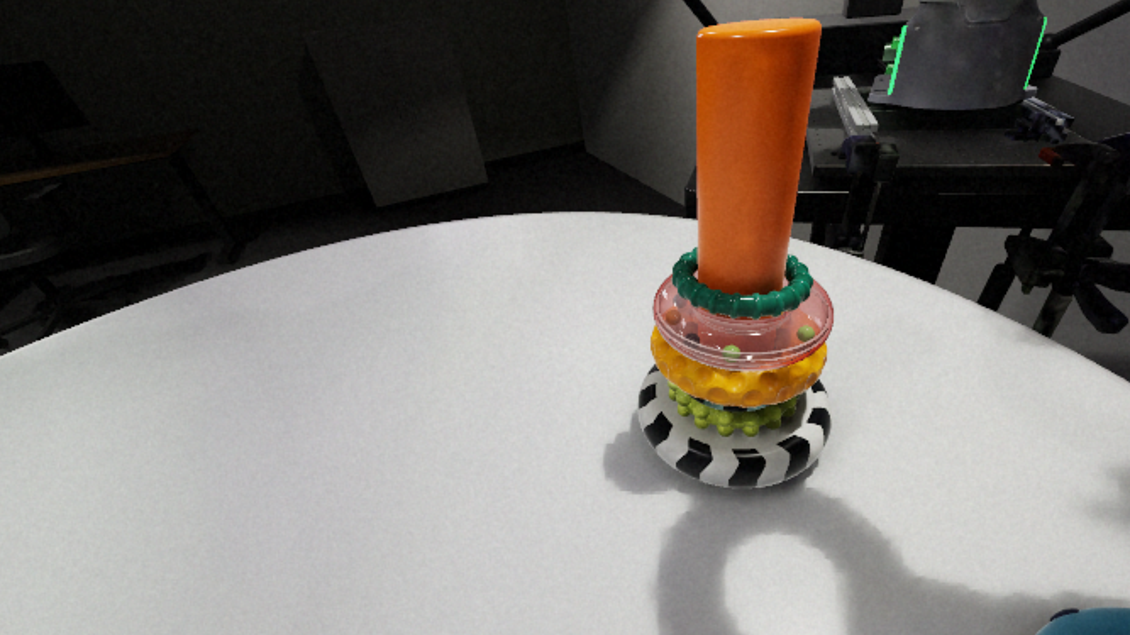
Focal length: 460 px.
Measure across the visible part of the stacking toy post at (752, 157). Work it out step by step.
True span: about 3.8 cm
Opposite edges: (696, 157), (802, 157)
Span in the image = 802 - 696 = 106 px
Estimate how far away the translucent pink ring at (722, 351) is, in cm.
19.8
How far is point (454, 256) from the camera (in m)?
0.473
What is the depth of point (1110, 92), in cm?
120.4
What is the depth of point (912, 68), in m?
0.561
